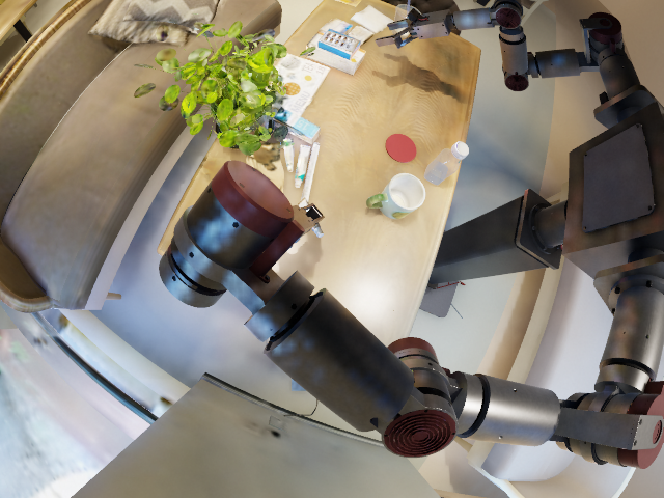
Relative to the camera, the white box located at [323, 56] sits at a depth of 75.5 centimetres.
From the white wrapped straw located at [307, 188] to the green potted plant located at [251, 99] it is 27.3 centimetres.
The spot at [321, 399] and the white box located at [323, 56] are 87.3 centimetres apart.
The direct distance between the clear plastic water bottle located at [437, 173] and the spot at [628, 330] works out to 55.7 centimetres.
The z-distance from the camera to the pill blister card located at [338, 38] is 71.2 centimetres.
The distance between the camera and the clear plastic water bottle located at [437, 173] comes out to 70.2 centimetres.
Comparing how far the spot at [598, 243] and the white wrapped straw located at [307, 188] are from the camera, the nearer is the spot at [598, 243].
The depth of the green potted plant located at [251, 99] exceeds that of the spot at [531, 406] by 21.5 centimetres.
